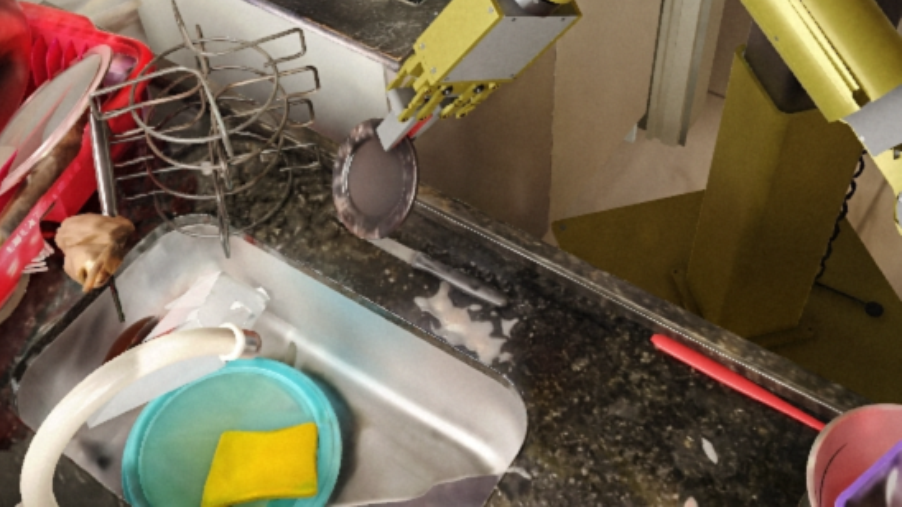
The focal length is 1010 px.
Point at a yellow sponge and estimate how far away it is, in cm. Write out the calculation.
Location: (246, 466)
Edge pixels: (209, 470), (317, 459)
Size in the image = sqrt((317 - 209)^2 + (470 - 459)^2) = 109 px
Real size ≈ 10.9 cm
Depth = focal length * real size / size in the image = 1010 * 10.9 / 109 = 101.0 cm
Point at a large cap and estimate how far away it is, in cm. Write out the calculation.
Location: (359, 186)
Edge pixels: (376, 118), (376, 239)
Size in the image = 239 - 118 = 121 px
Real size ≈ 11.2 cm
Depth = focal length * real size / size in the image = 1010 * 11.2 / 121 = 93.5 cm
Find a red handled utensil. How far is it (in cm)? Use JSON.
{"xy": [736, 384], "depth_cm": 90.0}
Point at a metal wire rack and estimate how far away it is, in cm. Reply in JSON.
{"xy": [285, 96], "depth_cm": 107.2}
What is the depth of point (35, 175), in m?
1.047
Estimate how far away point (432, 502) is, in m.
0.983
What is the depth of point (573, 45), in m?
1.752
